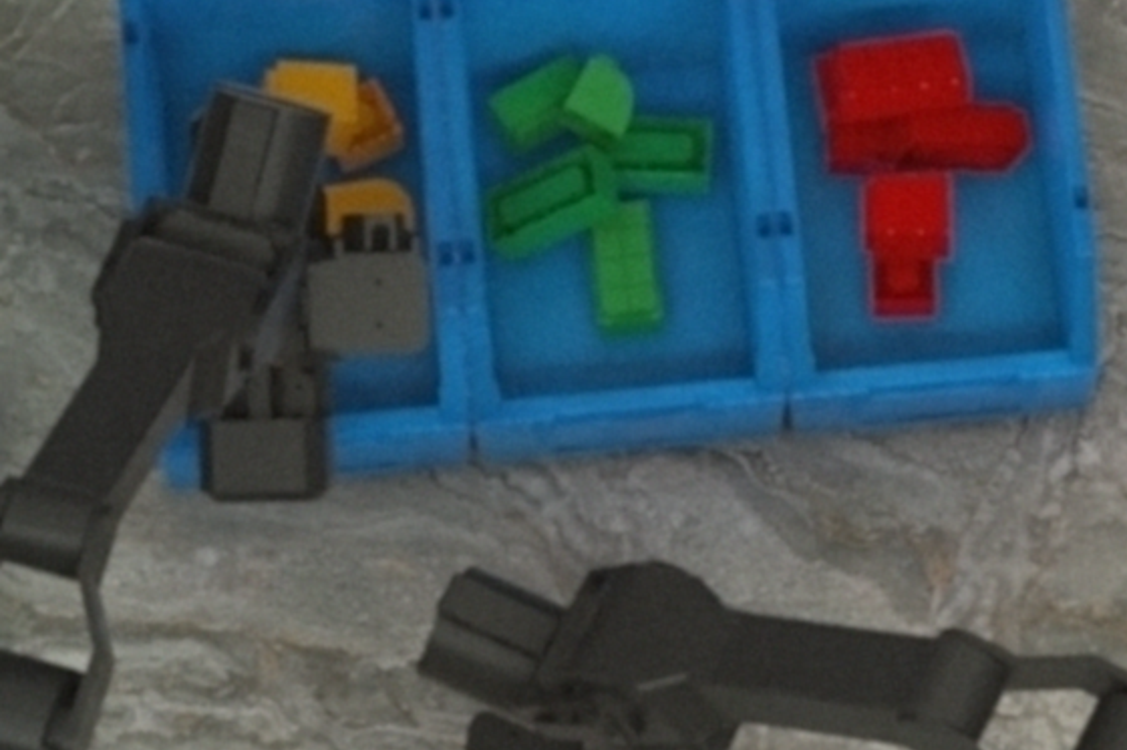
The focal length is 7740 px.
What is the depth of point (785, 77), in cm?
386.0
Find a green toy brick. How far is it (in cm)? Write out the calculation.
Location: (572, 208)
Endpoints: (487, 233), (613, 173)
Apparent size = sqrt((613 - 487)^2 + (233 - 173)^2) = 140 px
Real size: about 6.9 cm
Depth = focal length * real size / apparent size = 7740 * 6.9 / 140 = 381.5 cm
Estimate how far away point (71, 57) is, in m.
3.859
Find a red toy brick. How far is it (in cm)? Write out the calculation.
Location: (924, 81)
Endpoints: (831, 85), (965, 67)
Apparent size = sqrt((965 - 831)^2 + (85 - 67)^2) = 135 px
Real size: about 6.7 cm
Depth = focal length * real size / apparent size = 7740 * 6.7 / 135 = 384.1 cm
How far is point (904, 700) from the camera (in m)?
3.295
